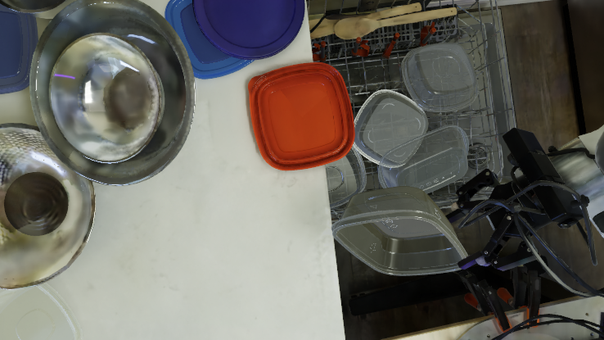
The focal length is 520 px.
Please report the distance between the lens and the wooden utensil at (346, 29). Tell me briefly.
About 127.6 centimetres.
Find the distance between the clear container at (412, 241) and the camera. Tell me briefly.
About 83.9 centimetres.
what's the real distance the spot at pixel (256, 107) to the clear container at (412, 241)
Answer in a sentence.
It's about 34.3 centimetres.
closer one? the dish rack at (357, 99) / the spot at pixel (272, 106)
Tell me briefly.
The spot at pixel (272, 106).
Give me the range from the camera to the red lid at (312, 111). Answer in a sentence.
That's 89.9 centimetres.
Checking: how far is the spot at pixel (256, 107) from my camera right now? Tell me briefly.
Looks like 89.6 centimetres.
Depth estimate for the spot at pixel (471, 313), please. Tell me briefly.
Maybe 181.7 centimetres.
How far away from the viewer does the spot at pixel (355, 56) sit? Tell me briefly.
129.0 centimetres from the camera.
